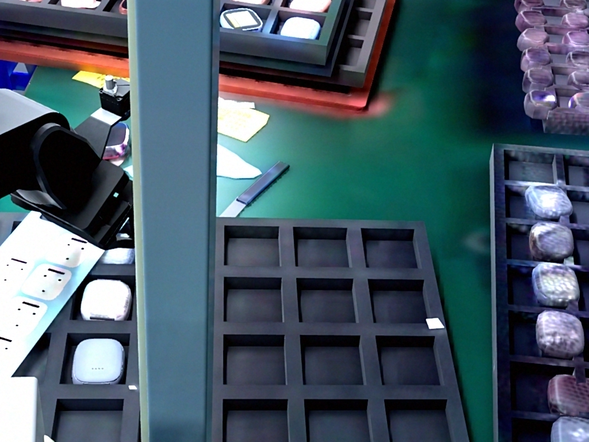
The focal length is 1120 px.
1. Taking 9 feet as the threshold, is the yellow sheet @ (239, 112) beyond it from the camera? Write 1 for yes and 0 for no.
0
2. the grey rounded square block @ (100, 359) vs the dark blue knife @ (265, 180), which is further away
the dark blue knife
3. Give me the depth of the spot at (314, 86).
4.7 feet
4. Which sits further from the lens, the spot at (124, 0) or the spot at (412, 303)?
the spot at (124, 0)
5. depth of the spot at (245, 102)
4.6 feet
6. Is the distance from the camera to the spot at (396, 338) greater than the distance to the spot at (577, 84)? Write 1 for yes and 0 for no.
0
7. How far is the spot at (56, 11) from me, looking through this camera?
4.5 feet
